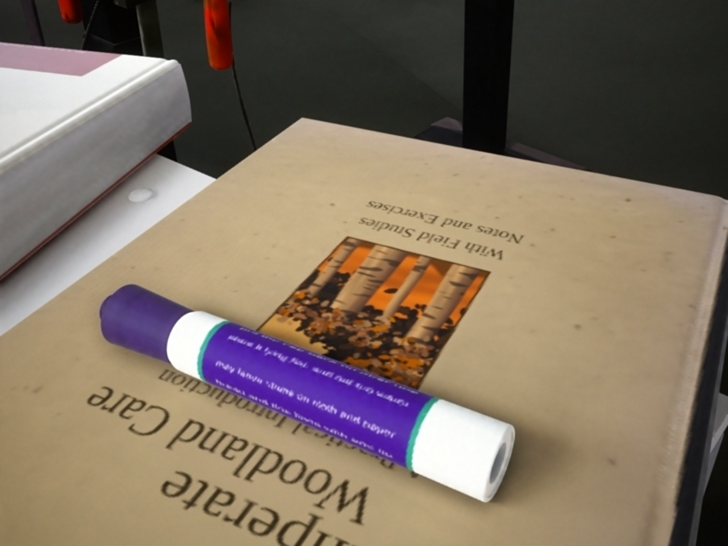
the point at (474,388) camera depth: 0.207 m.
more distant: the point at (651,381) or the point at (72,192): The point at (72,192).
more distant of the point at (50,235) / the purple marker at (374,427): The point at (50,235).
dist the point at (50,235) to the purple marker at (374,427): 0.263 m.
